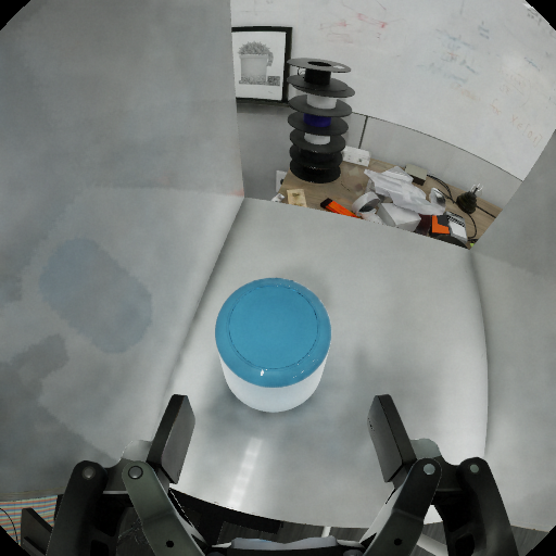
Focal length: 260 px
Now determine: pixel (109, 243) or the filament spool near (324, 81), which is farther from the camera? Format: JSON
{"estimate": "filament spool near (324, 81)"}
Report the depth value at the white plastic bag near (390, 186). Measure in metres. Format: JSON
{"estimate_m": 0.759}
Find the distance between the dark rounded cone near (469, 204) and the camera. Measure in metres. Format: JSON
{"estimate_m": 0.818}
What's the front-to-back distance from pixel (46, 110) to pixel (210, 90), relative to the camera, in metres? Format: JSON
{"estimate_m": 0.096}
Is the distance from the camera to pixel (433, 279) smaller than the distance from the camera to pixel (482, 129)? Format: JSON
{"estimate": true}
